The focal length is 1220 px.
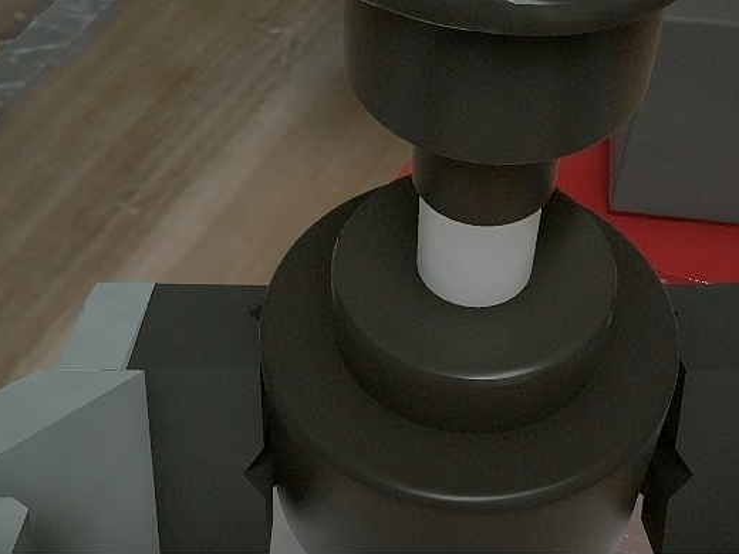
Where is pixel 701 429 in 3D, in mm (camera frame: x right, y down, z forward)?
(24, 11, 87)

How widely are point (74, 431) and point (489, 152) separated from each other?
1.36 inches

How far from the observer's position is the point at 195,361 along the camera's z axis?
0.09 meters

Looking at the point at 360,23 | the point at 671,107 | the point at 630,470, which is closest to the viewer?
the point at 360,23

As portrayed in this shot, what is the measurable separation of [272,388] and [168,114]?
289 millimetres

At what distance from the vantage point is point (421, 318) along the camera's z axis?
80mm

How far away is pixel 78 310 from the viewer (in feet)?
1.03

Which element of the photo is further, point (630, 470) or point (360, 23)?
point (630, 470)

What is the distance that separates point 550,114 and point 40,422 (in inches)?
1.51

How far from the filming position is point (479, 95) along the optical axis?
0.196 feet

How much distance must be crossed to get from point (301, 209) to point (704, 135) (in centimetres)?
12.8

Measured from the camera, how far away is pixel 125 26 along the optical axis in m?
0.39

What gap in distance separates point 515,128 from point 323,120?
30.4 centimetres

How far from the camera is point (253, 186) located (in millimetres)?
344

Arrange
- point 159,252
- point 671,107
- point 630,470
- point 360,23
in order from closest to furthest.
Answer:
point 360,23 → point 630,470 → point 671,107 → point 159,252

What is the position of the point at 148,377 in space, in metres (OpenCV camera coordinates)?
(-0.016, 0.007, 0.085)

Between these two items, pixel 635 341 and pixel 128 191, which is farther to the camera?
pixel 128 191

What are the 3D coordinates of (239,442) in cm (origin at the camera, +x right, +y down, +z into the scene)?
(-0.9, 1.2, 8.8)

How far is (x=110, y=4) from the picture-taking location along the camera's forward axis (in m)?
0.39

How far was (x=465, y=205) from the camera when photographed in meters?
0.07

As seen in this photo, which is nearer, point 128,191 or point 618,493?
point 618,493

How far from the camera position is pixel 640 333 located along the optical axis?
3.42 inches

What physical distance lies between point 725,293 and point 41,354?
0.24m
